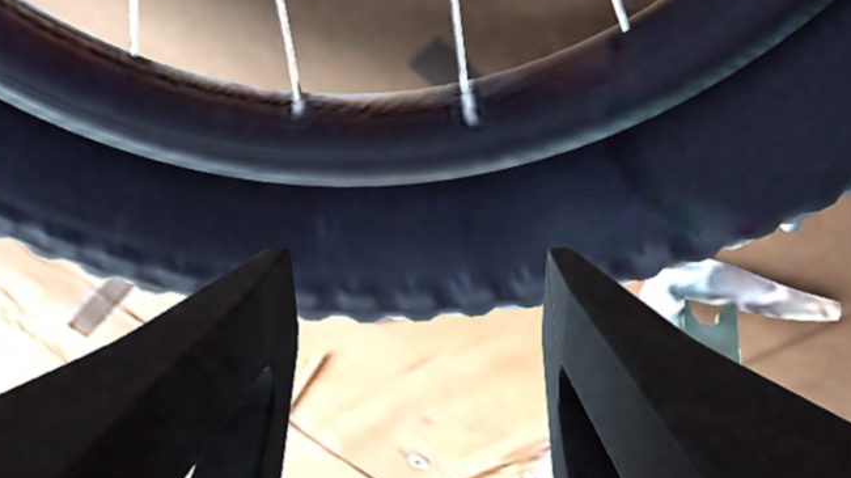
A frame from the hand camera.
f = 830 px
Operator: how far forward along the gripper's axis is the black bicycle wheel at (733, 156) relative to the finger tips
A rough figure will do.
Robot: That'd be 10 cm.
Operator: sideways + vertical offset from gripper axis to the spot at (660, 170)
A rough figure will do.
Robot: In the gripper's own frame, pointing the fingers straight at the spot at (660, 170) calls for a shift of 6 cm right and 4 cm down.
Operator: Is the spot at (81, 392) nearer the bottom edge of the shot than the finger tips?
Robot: Yep.
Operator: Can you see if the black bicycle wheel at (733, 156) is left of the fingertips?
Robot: Nope.
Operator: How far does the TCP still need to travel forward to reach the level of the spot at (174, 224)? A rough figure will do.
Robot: Something like 11 cm.
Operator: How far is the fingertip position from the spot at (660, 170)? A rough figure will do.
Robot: The spot at (660, 170) is 12 cm away.
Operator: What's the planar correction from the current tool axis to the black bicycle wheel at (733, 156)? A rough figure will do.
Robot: Move the gripper 7 cm right and 3 cm down.
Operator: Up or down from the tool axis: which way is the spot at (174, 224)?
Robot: In the gripper's own frame, the vertical direction toward the spot at (174, 224) is down.
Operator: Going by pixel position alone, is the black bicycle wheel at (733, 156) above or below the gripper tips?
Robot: The black bicycle wheel at (733, 156) appears above the gripper tips in the image.
